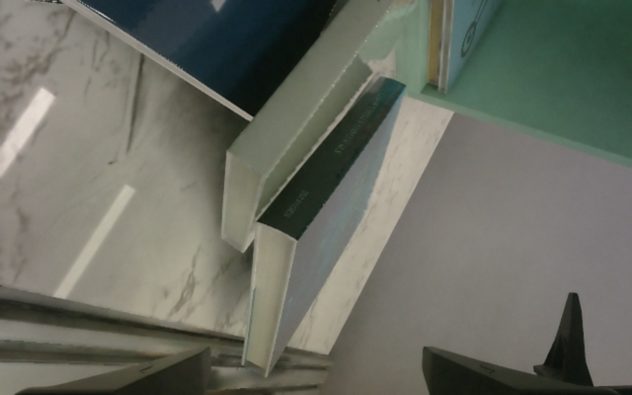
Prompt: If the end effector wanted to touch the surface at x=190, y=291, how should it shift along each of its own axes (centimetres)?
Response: left 8.5, down 2.2, forward 12.0

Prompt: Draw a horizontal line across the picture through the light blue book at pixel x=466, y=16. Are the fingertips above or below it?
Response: below

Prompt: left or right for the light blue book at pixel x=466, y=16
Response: right

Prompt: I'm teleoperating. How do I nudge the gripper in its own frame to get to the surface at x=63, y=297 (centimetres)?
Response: left 12.1, up 1.0, forward 3.4

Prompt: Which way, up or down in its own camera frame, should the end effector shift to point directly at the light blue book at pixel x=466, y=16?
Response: up

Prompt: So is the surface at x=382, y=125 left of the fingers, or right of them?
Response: right

